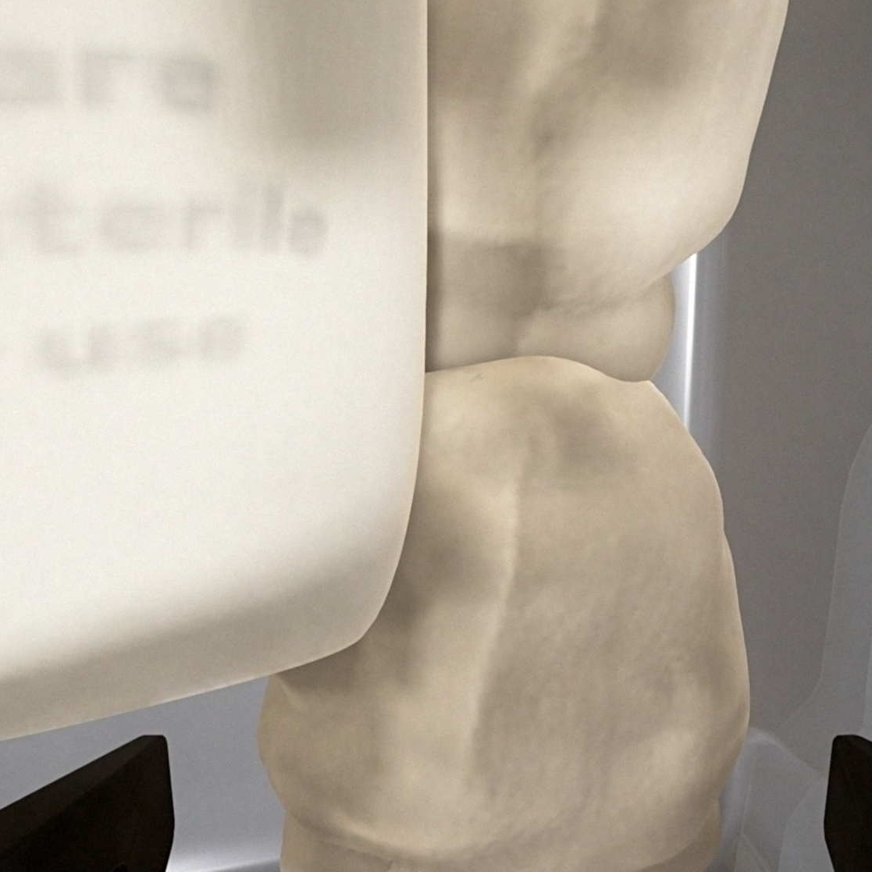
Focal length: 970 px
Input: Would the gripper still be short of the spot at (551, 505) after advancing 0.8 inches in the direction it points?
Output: no
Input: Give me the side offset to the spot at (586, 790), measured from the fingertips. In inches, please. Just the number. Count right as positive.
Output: 0.5
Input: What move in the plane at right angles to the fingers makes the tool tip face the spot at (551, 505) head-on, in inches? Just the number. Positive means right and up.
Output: [0.2, 1.2]
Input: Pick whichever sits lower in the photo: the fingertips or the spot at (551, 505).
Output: the fingertips
